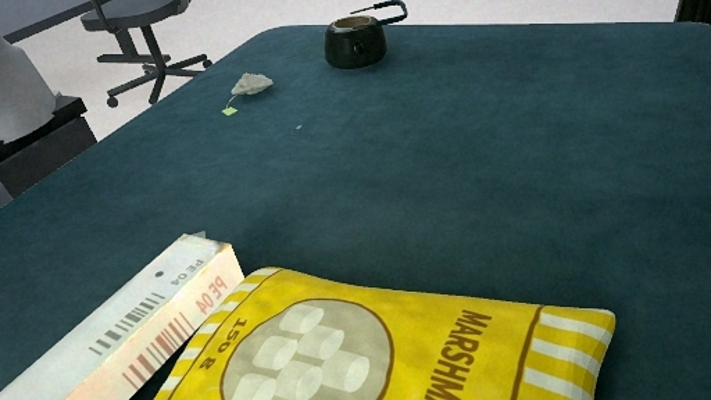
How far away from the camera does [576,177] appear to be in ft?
1.360

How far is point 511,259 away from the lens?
35.0 cm

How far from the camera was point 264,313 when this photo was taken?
29.8cm

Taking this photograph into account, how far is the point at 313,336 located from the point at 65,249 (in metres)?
0.294

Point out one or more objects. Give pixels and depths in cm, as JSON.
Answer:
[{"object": "dark round pot", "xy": [368, 43], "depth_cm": 65.1}, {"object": "tea bag", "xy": [245, 85], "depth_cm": 63.9}]

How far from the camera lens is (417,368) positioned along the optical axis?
0.245 m

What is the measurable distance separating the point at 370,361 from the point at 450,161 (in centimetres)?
25.6

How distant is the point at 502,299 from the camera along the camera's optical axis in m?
0.322

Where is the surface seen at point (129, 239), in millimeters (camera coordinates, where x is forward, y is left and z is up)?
(434, 205, -36)

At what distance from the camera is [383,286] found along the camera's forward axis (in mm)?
346

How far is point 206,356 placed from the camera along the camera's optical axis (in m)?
0.280

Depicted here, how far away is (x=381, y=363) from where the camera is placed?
25.0 centimetres

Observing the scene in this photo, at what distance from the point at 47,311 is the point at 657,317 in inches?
17.15

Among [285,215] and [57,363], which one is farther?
[285,215]

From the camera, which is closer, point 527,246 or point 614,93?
point 527,246

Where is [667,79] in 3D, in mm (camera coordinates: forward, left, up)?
(527, -344, 133)

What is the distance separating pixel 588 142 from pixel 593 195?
8.3cm

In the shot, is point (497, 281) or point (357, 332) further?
point (497, 281)
